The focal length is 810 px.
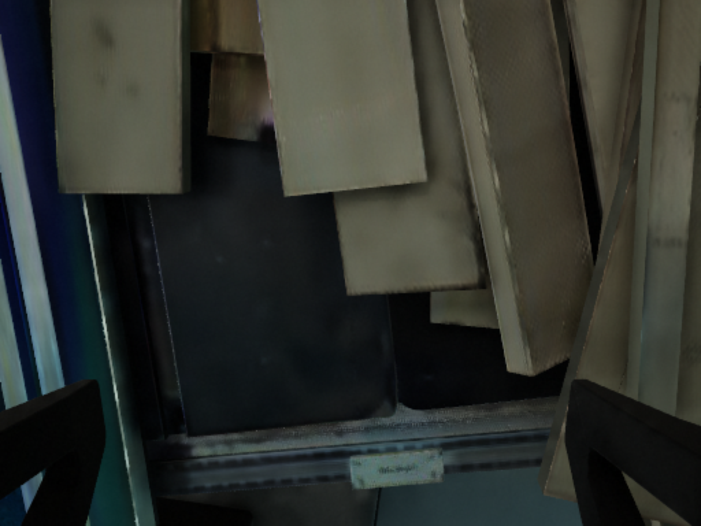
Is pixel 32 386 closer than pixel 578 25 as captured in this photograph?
No

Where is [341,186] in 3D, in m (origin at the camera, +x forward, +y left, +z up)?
(0.351, 0.004, 0.033)

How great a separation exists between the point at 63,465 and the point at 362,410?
293 mm

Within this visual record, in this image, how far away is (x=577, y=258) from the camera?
14.74 inches

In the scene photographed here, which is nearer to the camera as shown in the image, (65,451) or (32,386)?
(65,451)

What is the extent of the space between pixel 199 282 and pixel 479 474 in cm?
92.8

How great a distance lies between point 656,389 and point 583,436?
18.9 cm

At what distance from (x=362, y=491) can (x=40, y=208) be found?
2.556 feet

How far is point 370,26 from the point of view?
0.339 metres

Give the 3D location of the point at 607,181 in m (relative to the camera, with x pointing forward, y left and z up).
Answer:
(0.351, -0.111, 0.035)

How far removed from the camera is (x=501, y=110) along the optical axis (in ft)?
1.131

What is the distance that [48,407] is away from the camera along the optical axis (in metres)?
0.129

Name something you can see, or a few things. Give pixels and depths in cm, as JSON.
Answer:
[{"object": "narrow pale board", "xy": [508, 134], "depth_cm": 34.7}, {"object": "long pale board", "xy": [604, 62], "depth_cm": 34.3}, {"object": "short pale board", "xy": [341, 108], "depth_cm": 34.5}]

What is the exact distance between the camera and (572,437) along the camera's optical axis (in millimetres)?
152

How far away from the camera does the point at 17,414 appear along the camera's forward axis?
0.406ft

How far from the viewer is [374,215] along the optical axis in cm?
36.3

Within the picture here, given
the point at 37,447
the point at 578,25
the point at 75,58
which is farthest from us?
the point at 75,58

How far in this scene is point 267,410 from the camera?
0.430m
